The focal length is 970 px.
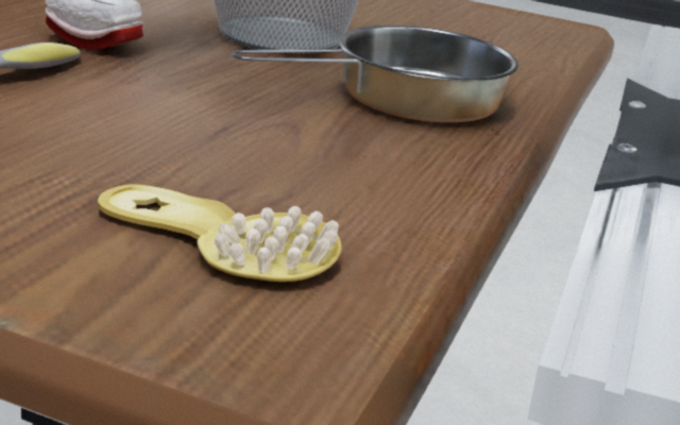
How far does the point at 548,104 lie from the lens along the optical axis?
1.932 ft

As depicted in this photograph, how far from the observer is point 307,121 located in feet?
1.691

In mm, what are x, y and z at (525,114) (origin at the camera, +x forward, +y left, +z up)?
(567, -109, 58)

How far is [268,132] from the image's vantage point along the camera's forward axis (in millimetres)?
495

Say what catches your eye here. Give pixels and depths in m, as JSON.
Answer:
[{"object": "metal pan", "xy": [413, 82], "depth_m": 0.519}, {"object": "yellow hairbrush", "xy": [256, 245], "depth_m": 0.359}]

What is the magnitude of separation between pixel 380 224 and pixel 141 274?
4.30 inches

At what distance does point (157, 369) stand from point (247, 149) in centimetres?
18.8

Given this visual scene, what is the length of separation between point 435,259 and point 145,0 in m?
0.402

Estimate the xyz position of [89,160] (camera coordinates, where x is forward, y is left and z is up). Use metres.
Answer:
(0.438, 0.113, 0.023)

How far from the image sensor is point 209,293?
34.6cm

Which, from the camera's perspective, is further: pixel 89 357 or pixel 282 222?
pixel 282 222

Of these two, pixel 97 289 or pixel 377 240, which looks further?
pixel 377 240

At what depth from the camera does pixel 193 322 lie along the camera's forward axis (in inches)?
12.92

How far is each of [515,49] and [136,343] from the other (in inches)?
18.05

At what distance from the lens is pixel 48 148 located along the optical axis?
0.446 m

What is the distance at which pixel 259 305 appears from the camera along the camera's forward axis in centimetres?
34.3

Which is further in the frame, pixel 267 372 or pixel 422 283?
pixel 422 283

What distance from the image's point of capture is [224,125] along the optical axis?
496mm
